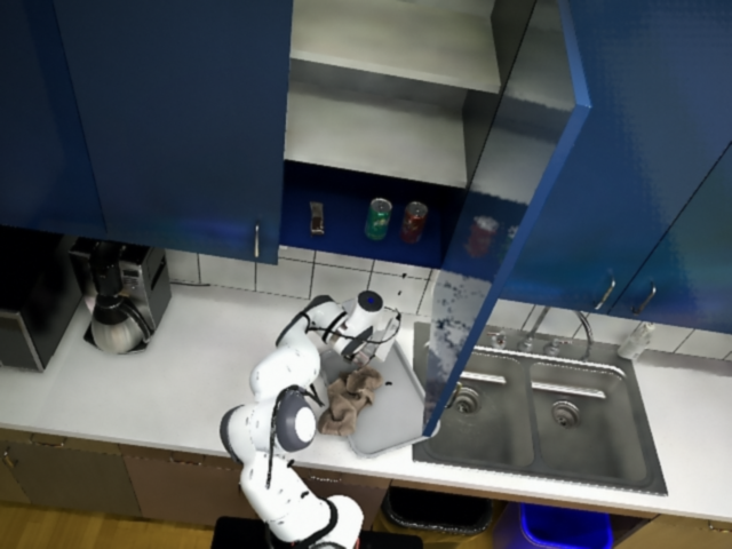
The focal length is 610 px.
the low door near (45, 470) camera depth ... 2.09m
3D distance between the white soap bottle near (635, 339) and the cupboard door near (472, 264) ... 1.35m
depth at the spot at pixel (31, 251) ... 1.79m
camera-nearest of the spot at pixel (619, 405) and the cupboard door near (472, 264) ... The cupboard door near (472, 264)
the spot at pixel (31, 251) → the low door near (45, 470) length ... 0.81m
the white soap bottle near (635, 339) z distance from camera ... 2.20m
